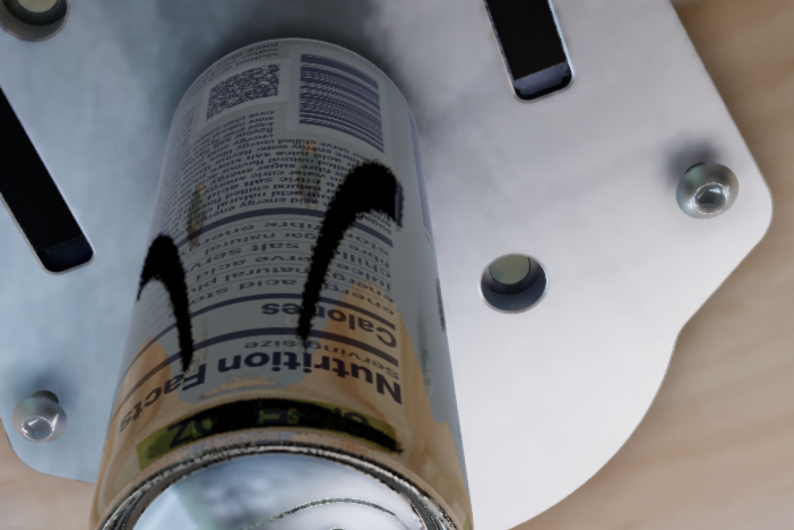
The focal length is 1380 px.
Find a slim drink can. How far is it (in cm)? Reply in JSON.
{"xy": [299, 452], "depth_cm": 17.4}
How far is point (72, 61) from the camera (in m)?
0.284
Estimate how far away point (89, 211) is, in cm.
30.3
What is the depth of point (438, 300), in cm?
22.4
